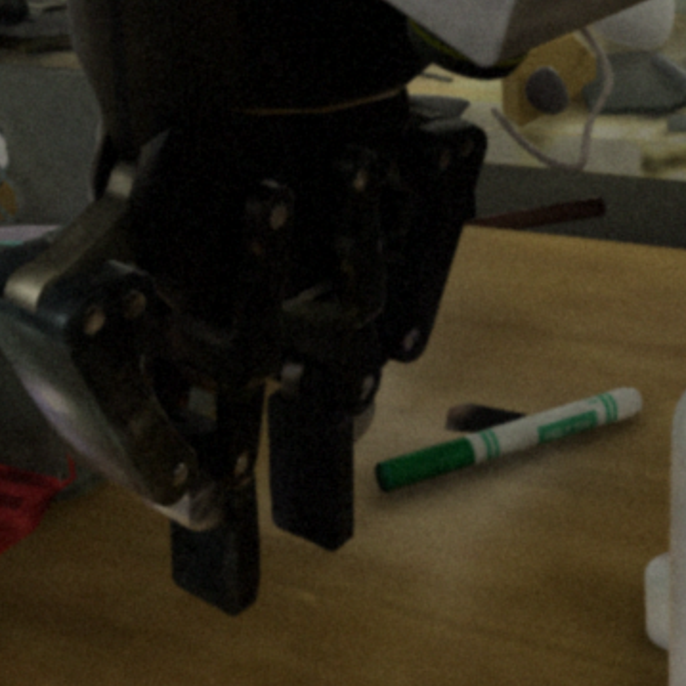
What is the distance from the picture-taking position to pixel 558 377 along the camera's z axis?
0.782 metres

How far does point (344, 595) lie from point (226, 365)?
297mm

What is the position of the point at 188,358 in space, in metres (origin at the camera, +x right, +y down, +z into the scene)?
(-0.033, 0.003, 0.332)

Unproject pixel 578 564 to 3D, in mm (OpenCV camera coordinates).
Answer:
(93, 88, 613)

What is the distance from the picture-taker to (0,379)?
0.691 meters

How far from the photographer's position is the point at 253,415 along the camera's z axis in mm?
335

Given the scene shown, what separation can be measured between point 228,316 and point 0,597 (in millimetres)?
343

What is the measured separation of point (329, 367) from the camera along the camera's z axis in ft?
1.202

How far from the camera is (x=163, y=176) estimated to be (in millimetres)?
296

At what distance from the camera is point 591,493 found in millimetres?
666

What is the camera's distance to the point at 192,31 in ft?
0.924

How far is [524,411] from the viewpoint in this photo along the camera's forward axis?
748 millimetres

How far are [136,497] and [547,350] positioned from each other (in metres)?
0.241

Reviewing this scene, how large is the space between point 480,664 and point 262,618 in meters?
0.091

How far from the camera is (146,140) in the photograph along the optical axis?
0.295m

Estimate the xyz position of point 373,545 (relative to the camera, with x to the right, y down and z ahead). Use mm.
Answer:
(13, 84, 641)
